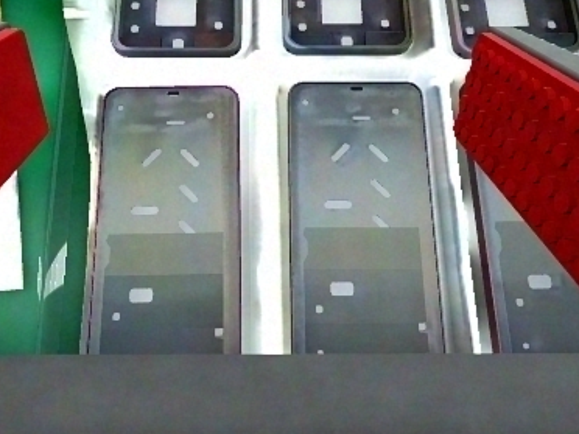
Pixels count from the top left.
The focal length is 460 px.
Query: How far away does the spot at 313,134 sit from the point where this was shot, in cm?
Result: 24.6 cm.
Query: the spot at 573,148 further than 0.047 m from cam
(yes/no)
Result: Yes.
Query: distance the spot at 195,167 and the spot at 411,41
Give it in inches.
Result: 5.6 in.
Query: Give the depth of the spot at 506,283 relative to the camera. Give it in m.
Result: 0.239 m.
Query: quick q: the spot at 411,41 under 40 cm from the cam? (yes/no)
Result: Yes.
